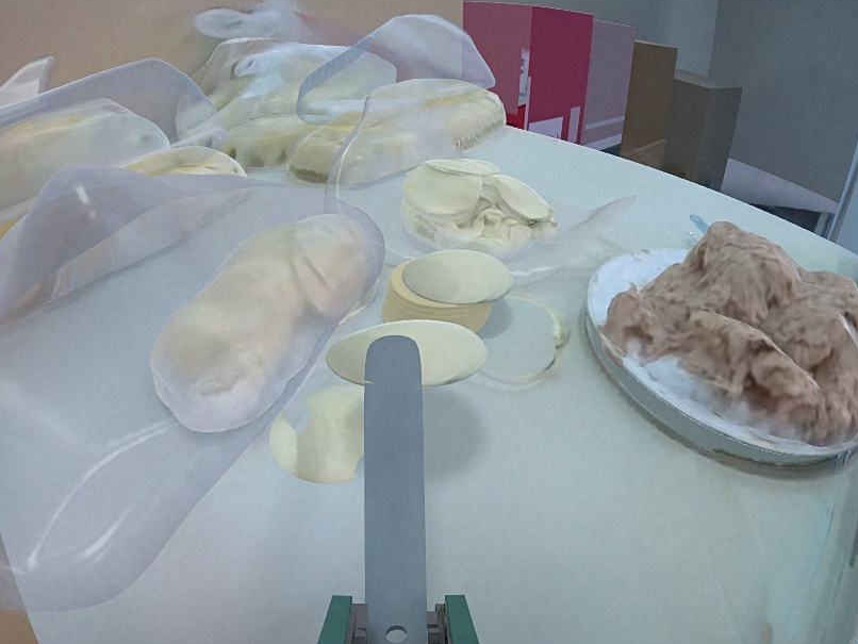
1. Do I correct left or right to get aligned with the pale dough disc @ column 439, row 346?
right
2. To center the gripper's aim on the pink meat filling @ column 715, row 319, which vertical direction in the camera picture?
up
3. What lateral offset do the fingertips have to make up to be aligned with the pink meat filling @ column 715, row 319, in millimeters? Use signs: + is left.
-181
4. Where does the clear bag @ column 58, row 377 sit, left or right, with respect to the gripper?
left
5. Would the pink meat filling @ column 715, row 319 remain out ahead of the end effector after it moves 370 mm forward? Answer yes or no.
No.
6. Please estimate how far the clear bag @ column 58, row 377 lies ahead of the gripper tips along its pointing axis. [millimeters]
97
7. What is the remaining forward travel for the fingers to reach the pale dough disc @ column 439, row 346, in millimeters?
140
